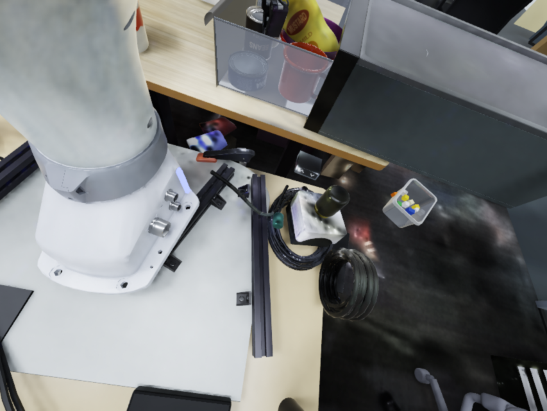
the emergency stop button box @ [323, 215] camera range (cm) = 32.9
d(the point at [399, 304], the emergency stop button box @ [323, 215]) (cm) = 129.0
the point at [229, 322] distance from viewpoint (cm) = 31.8
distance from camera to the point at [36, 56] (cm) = 10.4
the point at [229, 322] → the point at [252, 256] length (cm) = 10.3
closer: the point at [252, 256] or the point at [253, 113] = point at [252, 256]
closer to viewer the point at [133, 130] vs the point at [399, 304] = point at [133, 130]
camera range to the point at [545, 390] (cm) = 106.5
